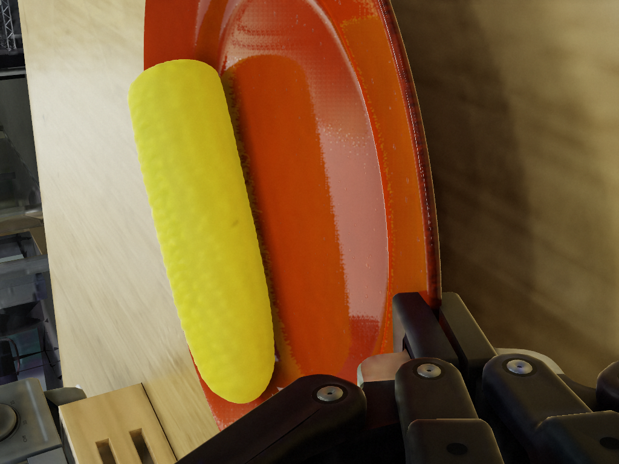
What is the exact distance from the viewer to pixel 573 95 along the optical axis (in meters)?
0.163

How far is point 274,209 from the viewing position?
0.290 m

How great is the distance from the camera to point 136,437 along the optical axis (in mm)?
604

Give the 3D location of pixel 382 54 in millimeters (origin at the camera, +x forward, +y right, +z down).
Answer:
(163, 17, -41)

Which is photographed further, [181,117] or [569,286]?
[181,117]

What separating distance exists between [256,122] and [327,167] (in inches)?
2.48

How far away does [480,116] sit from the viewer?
0.191 metres

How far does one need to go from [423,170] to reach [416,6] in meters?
0.073

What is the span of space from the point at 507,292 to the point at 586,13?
2.93 inches

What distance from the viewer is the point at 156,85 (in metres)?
0.296

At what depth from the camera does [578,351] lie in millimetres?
176

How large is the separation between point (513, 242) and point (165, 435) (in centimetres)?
41.7

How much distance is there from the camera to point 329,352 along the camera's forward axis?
26.4 centimetres

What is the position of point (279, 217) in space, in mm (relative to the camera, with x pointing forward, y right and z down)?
(287, -12, -6)

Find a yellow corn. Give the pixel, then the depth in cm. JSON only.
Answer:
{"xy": [185, 101], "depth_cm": 29.6}

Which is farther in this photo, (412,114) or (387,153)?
(387,153)

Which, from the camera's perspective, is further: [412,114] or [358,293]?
[358,293]

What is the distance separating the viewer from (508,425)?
0.117 m
